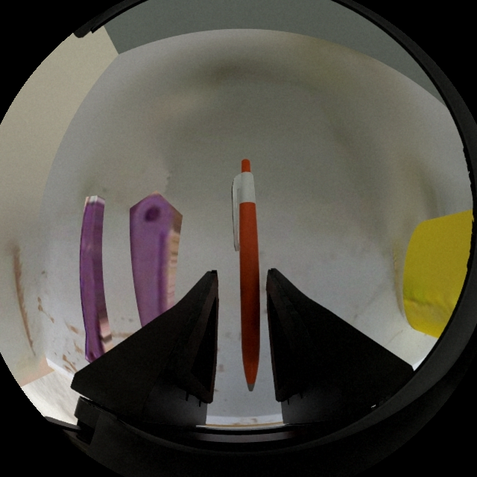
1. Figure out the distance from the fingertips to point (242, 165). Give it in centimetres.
I estimate 6.5 centimetres.
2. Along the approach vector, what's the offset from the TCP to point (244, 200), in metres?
That'd be 0.022 metres.
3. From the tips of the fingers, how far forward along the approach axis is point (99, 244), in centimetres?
Around 1.3 centimetres to go.
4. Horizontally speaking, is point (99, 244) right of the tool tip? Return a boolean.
False
